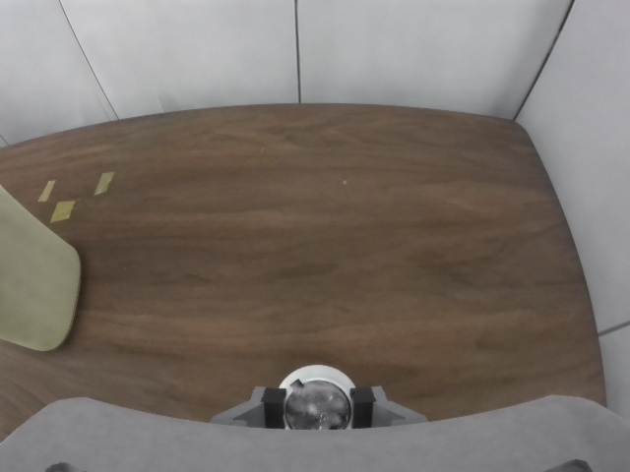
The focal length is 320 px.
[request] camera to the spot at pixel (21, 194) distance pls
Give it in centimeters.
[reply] Estimated at 37.9 centimeters.
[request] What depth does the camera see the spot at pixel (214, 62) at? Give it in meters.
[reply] Its depth is about 0.452 meters.
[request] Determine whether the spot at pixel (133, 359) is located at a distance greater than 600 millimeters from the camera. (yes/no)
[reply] no
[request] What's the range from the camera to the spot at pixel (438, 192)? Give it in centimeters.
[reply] About 37.0 centimeters from the camera.
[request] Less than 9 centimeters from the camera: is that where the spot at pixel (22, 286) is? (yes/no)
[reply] no
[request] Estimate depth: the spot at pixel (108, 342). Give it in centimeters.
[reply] It's roughly 28.1 centimeters from the lens.
